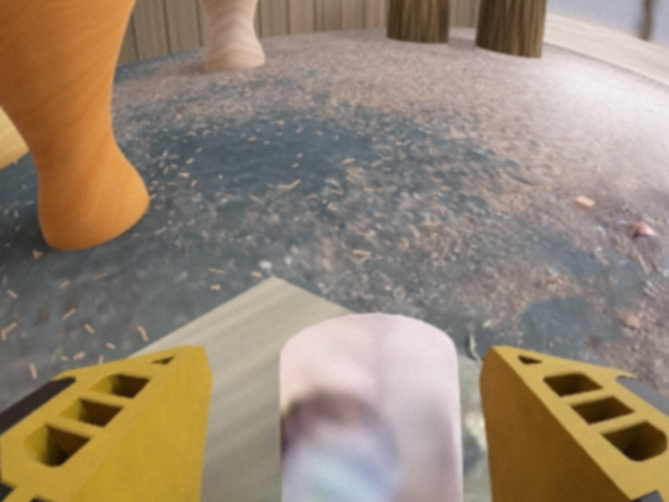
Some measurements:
[INFO] TCP aim correction toward the point at column 477, row 402: 0.05 m to the right, 0.06 m down
[INFO] distance camera to the point at column 399, row 321: 0.11 m
[INFO] the point at column 342, row 339 distance from lens: 0.10 m
